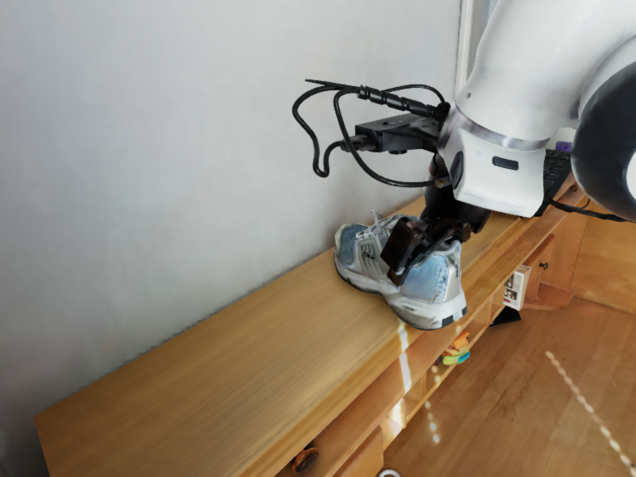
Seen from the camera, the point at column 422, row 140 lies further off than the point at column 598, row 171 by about 6.0 inches.
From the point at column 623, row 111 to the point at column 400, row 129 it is 7.5 inches.
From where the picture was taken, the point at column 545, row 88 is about 10.4 inches away.
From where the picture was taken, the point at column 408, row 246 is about 14.7 inches away.
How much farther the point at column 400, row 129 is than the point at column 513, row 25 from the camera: 4.2 inches.
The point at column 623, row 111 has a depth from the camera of 7.6 inches.
